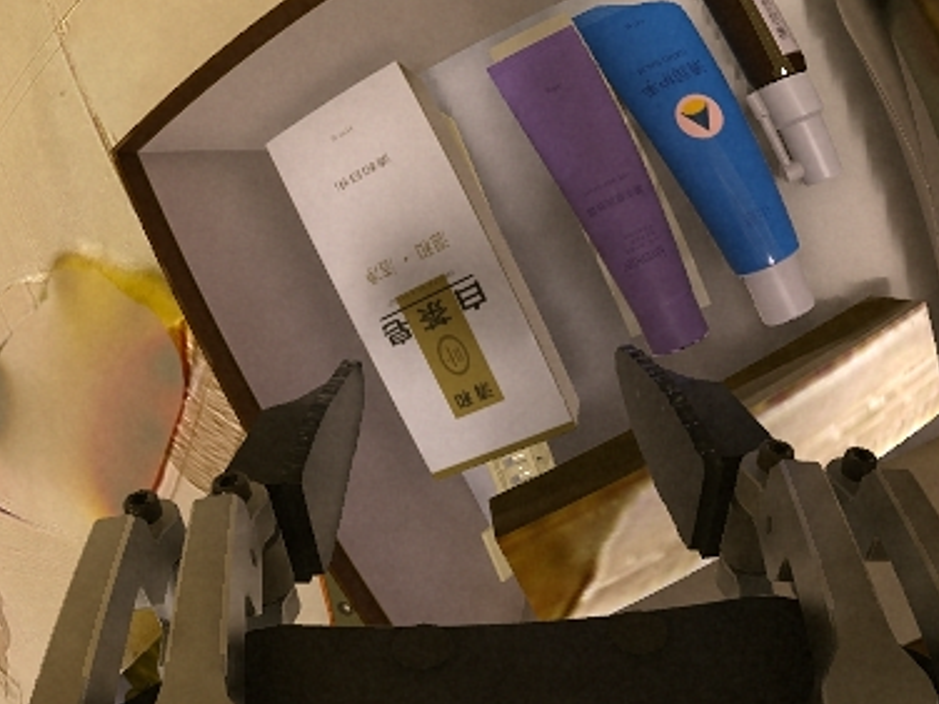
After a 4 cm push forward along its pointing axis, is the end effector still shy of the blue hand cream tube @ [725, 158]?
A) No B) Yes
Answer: B) Yes
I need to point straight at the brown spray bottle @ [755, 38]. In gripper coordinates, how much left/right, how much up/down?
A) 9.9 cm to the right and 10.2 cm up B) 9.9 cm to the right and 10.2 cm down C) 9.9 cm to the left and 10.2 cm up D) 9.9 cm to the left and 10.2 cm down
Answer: A) 9.9 cm to the right and 10.2 cm up
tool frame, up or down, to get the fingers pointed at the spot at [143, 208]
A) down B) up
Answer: B) up
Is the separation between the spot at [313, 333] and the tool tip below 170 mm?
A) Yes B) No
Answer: A) Yes
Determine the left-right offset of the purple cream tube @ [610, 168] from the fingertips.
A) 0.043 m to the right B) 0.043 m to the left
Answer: A) 0.043 m to the right
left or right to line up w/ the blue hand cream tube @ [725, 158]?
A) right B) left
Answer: A) right
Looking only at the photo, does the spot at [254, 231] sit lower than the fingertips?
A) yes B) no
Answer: B) no
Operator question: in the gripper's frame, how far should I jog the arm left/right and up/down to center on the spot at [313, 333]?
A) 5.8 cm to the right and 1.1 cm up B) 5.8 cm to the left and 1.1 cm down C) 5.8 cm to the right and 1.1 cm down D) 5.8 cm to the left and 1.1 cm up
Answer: B) 5.8 cm to the left and 1.1 cm down
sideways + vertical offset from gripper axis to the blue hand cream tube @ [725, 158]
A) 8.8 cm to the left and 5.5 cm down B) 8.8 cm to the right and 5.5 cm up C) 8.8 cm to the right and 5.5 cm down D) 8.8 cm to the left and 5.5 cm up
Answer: B) 8.8 cm to the right and 5.5 cm up
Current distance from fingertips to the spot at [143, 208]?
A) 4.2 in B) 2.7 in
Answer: A) 4.2 in
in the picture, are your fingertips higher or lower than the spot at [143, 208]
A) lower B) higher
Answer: A) lower
